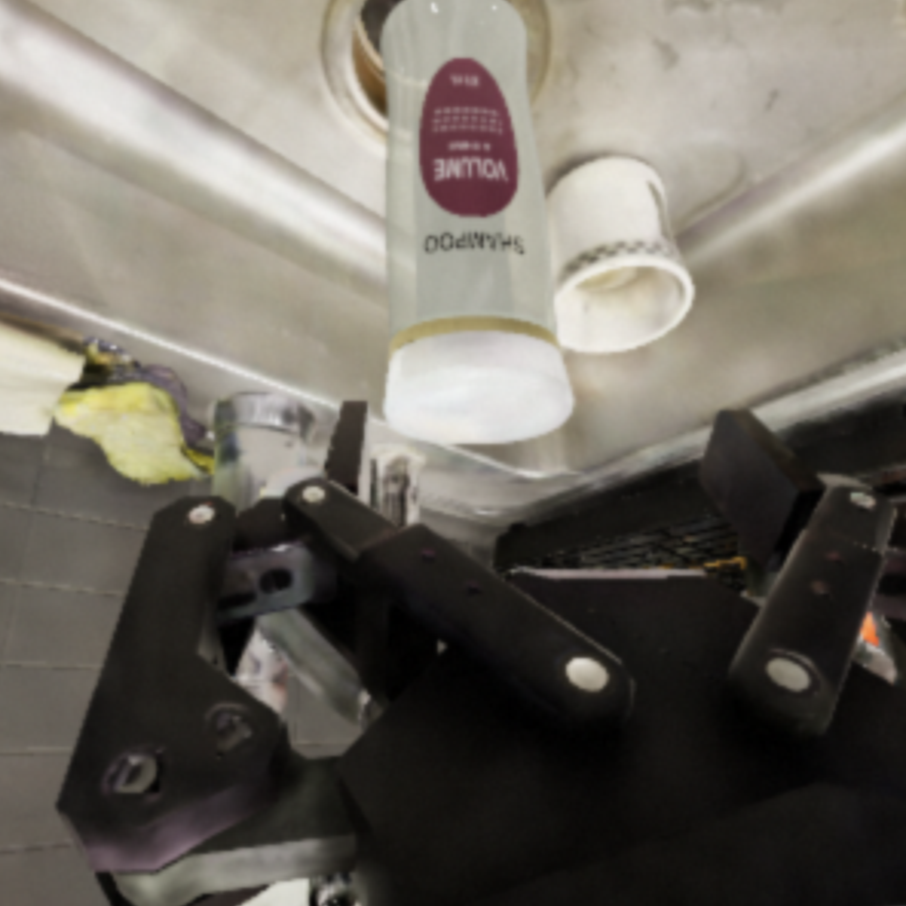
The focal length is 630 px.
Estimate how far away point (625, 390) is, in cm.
47.8
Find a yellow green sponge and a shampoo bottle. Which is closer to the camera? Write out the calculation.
Yellow green sponge: pixel (151, 396), depth ≈ 33.2 cm
Shampoo bottle: pixel (463, 108), depth ≈ 25.5 cm
Comparison: 25.5 < 33.2
Closer to the camera: shampoo bottle
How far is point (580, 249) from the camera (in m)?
0.35
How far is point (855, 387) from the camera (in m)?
0.38
